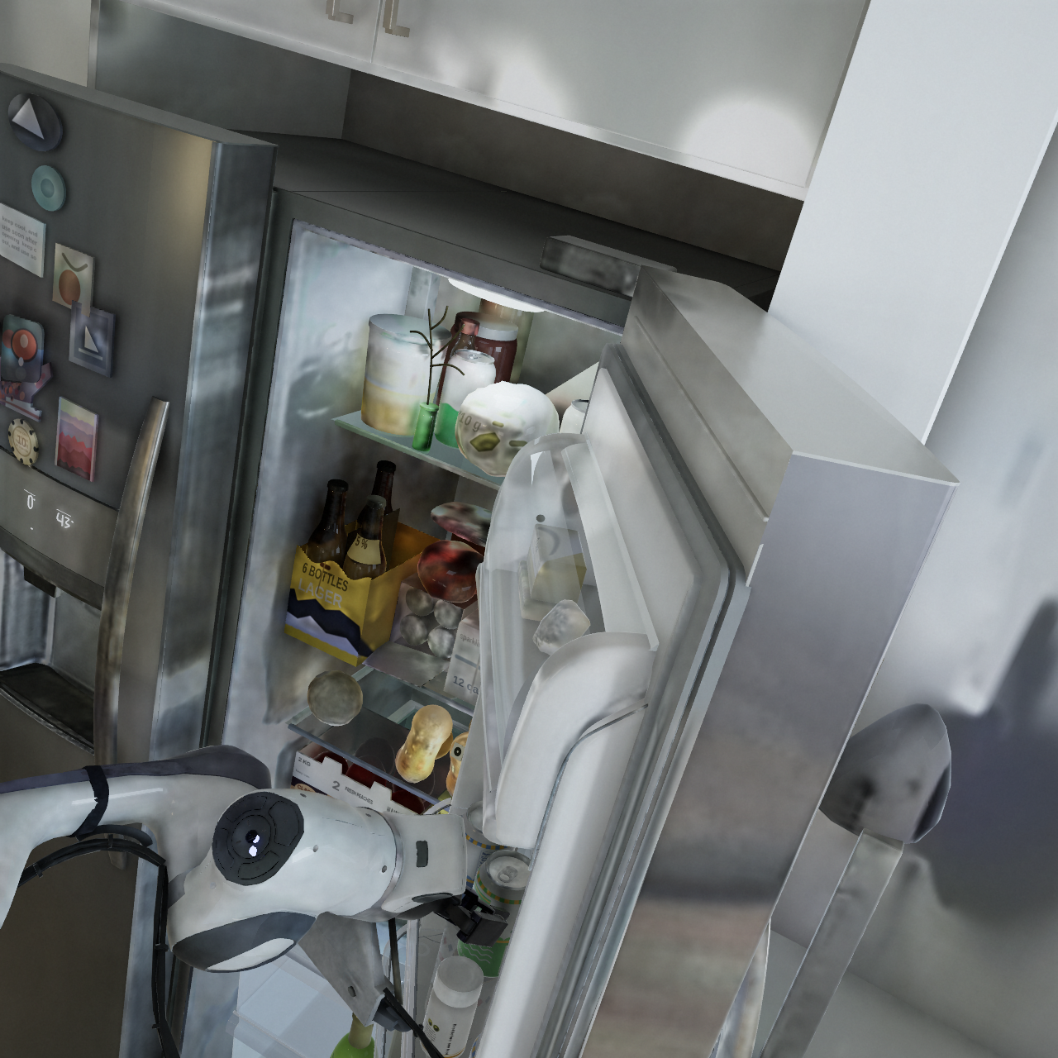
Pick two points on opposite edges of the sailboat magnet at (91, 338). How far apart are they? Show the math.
True size ≈ 7.5 cm
Endpoints: (90, 369), (93, 306)
Apparent size = sqrt((93 - 90)^2 + (369 - 306)^2) = 63 px
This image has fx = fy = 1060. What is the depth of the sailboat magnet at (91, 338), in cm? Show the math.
Depth = focal length * true size / apparent size = 1060 * 7.5 / 63 = 126.2 cm
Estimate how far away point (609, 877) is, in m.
0.685
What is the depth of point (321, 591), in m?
1.472
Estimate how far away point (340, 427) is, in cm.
145.8
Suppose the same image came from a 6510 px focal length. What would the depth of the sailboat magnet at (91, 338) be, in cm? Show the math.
Depth = focal length * true size / apparent size = 6510 * 7.5 / 63 = 775.0 cm
